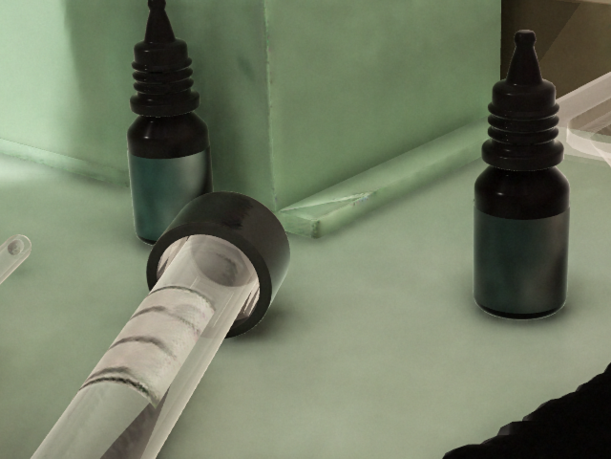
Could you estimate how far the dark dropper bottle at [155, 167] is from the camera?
about 369 mm
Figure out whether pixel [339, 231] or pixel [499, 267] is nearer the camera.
pixel [499, 267]
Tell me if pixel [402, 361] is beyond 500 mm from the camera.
no
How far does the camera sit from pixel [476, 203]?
about 323 mm
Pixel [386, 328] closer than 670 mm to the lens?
yes
